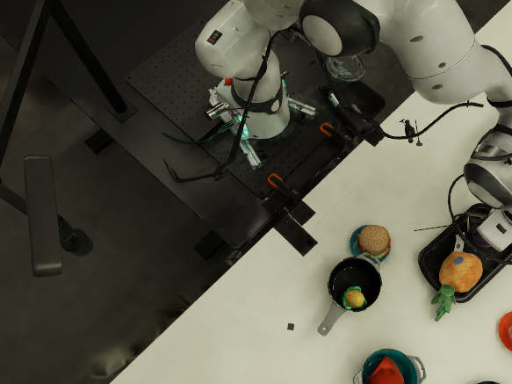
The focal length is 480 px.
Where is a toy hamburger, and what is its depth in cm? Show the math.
Location: (369, 242)
Endpoints: (357, 234), (390, 246)
Apparent size = sqrt((390 - 357)^2 + (246 - 234)^2) = 35 px
Real size: about 8.3 cm
Depth = focal length * real size / apparent size = 480 * 8.3 / 35 = 113.8 cm
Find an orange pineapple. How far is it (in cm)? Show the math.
Location: (456, 276)
Endpoints: (437, 321), (469, 253)
Apparent size = sqrt((469 - 437)^2 + (321 - 253)^2) = 75 px
Real size: about 16.8 cm
Depth = focal length * real size / apparent size = 480 * 16.8 / 75 = 107.5 cm
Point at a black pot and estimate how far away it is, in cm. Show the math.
Location: (370, 276)
Endpoints: (328, 290), (375, 301)
Apparent size = sqrt((375 - 328)^2 + (301 - 290)^2) = 48 px
Real size: about 10.3 cm
Depth = focal length * real size / apparent size = 480 * 10.3 / 48 = 103.0 cm
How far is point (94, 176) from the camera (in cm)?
206.5
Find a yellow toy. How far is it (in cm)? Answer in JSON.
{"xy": [353, 295], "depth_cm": 103.1}
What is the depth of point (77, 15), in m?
1.468
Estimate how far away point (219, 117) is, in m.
1.278
